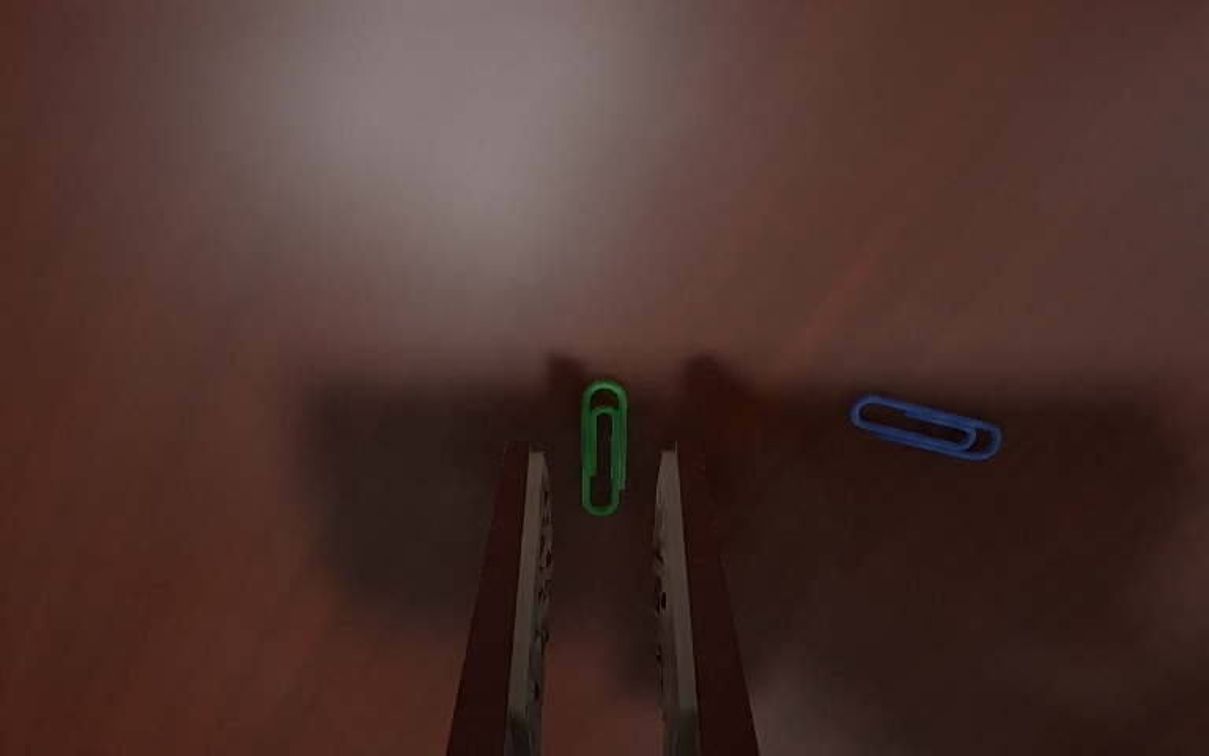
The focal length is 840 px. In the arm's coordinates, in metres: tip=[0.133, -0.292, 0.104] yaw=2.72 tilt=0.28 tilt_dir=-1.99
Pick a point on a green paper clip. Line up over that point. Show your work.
Green paper clip: at (587, 427)
Spot straight below the gripper: (603, 423)
Error right in the picture: about -0.003 m
Error up in the picture: about 0.001 m
Picture right, in the arm's axes = (cos(yaw), sin(yaw)) = (cos(2.72), sin(2.72)) = (-0.912, 0.409)
Picture up, in the arm's axes = (-sin(yaw), cos(yaw)) = (-0.409, -0.912)
Move = error right * picture right + error up * picture up = -0.003 * (-0.912, 0.409) + 0.001 * (-0.409, -0.912) = (0.002, -0.002) m
Target = tip + move = (0.133, -0.292) + (0.002, -0.002) = (0.135, -0.294) m
Length of the move = sqrt(0.002^2 + (-0.002)^2) = 0.003 m
Already lined up (within 0.02 m)? 0.003 < 0.02, so yes
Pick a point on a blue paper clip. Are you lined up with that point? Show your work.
Blue paper clip: at (937, 419)
Spot straight below the gripper: (603, 423)
Error right in the picture: about 0.058 m
Error up in the picture: about 0.003 m
Picture right, in the arm's axes = (cos(yaw), sin(yaw)) = (cos(2.72), sin(2.72)) = (-0.912, 0.409)
Picture up, in the arm's axes = (-sin(yaw), cos(yaw)) = (-0.409, -0.912)
Move = error right * picture right + error up * picture up = 0.058 * (-0.912, 0.409) + 0.003 * (-0.409, -0.912) = (-0.054, 0.021) m
Target = tip + move = (0.133, -0.292) + (-0.054, 0.021) = (0.079, -0.271) m
Length of the move = sqrt((-0.054)^2 + 0.021^2) = 0.058 m
Lined up (within 0.02 m)? 0.058 >= 0.02, so no
